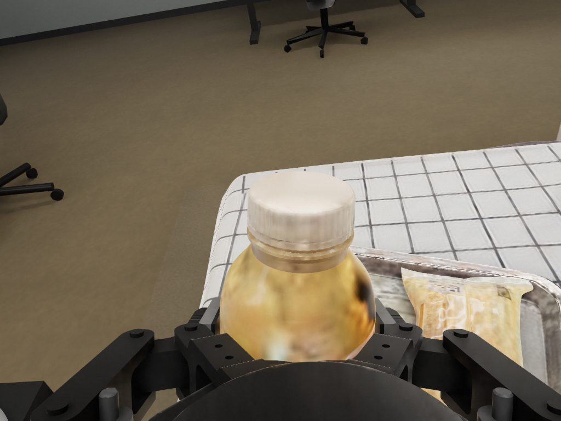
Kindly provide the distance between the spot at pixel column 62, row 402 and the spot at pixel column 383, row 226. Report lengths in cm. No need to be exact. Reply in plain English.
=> roughly 40 centimetres
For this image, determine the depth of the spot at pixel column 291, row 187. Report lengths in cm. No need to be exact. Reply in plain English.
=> It's about 16 centimetres away.
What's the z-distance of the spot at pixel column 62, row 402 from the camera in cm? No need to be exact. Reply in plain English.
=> Around 11 centimetres.
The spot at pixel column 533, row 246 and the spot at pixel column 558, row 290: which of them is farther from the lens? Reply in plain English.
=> The spot at pixel column 533, row 246 is deeper.
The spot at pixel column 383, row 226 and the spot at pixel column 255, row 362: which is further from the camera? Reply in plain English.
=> The spot at pixel column 383, row 226, by depth.
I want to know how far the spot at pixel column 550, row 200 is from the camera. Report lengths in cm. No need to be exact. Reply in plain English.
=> Close to 47 centimetres.
